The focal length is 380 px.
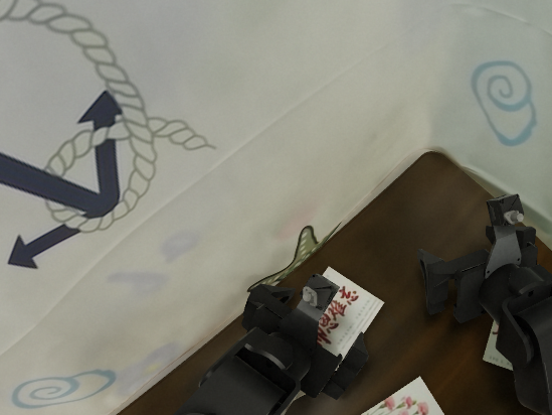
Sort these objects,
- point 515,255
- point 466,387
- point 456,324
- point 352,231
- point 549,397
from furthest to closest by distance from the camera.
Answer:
point 352,231 > point 456,324 > point 466,387 > point 515,255 > point 549,397

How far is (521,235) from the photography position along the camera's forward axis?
1.171ft

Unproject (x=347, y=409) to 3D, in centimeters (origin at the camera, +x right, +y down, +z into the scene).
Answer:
(8.7, 25.1, 41.5)

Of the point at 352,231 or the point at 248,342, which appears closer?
the point at 248,342

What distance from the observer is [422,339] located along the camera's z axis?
443 millimetres

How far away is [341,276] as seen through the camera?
497 millimetres

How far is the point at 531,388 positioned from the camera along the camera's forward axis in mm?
252

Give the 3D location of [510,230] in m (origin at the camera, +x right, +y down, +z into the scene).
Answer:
(0.224, 0.020, 0.310)

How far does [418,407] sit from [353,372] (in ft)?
0.434

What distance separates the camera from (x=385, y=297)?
477 millimetres

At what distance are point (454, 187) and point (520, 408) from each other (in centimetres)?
34.4

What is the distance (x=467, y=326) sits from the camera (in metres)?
0.441

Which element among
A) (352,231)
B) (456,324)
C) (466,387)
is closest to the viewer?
(466,387)

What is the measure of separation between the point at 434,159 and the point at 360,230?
0.180 metres

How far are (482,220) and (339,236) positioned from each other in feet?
0.733

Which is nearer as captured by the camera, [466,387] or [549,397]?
[549,397]

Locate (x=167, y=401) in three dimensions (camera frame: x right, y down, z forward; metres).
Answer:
(-0.149, 0.259, 0.445)

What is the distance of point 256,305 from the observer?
0.405 metres

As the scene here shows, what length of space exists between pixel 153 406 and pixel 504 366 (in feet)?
1.568

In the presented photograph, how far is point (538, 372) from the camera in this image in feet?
0.788

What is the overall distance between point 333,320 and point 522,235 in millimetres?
259

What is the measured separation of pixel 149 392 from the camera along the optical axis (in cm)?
45.3

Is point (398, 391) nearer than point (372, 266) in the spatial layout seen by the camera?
Yes
